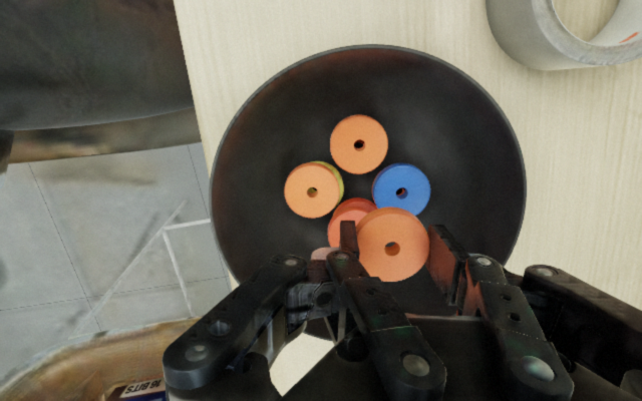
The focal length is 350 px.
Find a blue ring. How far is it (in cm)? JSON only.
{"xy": [390, 177], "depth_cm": 22.7}
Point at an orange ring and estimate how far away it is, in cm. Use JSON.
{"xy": [349, 125], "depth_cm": 21.6}
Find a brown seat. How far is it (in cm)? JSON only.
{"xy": [83, 352], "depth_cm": 60.1}
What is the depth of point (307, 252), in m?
0.258
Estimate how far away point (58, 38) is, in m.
0.330
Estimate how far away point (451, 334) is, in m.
0.092
